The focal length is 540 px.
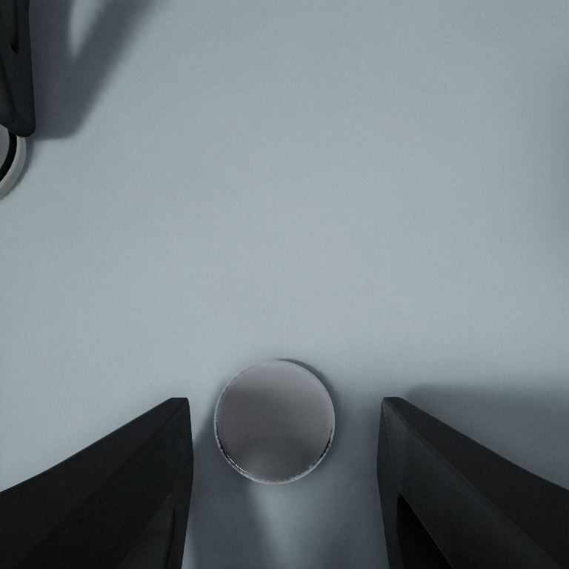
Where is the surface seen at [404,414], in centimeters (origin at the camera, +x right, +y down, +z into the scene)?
(1.6, 1.7, 7.1)

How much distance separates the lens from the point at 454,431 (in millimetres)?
63

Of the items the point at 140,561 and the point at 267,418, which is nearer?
the point at 140,561

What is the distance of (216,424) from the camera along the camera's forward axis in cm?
8.9

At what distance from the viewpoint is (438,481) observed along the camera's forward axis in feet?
0.18

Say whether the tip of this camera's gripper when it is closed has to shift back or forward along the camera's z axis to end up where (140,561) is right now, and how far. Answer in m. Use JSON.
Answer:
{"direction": "back", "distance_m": 0.018}

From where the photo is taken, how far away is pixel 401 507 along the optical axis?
0.236 ft

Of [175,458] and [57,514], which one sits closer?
[57,514]

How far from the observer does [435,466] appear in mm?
55

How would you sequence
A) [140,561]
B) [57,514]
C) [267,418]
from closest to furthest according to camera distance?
1. [57,514]
2. [140,561]
3. [267,418]

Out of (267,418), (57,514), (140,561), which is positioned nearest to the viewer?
(57,514)

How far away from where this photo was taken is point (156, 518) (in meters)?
0.07

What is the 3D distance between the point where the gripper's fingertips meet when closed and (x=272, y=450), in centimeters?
0.4

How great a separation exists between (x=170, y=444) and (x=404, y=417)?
3.0 cm

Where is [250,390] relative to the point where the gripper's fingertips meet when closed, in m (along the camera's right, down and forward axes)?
(-0.006, -0.006, 0.005)

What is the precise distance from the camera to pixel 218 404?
0.09 meters

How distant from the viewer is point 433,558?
0.224ft

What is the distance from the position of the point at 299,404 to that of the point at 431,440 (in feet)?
0.11

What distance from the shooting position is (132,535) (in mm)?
54

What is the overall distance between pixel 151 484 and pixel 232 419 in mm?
29

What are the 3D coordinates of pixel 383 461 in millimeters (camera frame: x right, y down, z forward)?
(15, 27, 81)

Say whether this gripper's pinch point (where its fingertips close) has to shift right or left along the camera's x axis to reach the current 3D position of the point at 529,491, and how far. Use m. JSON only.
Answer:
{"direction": "right", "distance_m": 0.020}

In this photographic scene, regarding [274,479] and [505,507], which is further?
[274,479]

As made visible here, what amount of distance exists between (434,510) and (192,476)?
0.04 meters

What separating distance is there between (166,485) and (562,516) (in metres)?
0.04

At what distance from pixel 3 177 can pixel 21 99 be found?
0.02 metres

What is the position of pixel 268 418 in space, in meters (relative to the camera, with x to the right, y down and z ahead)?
(-0.003, 0.022, 0.089)
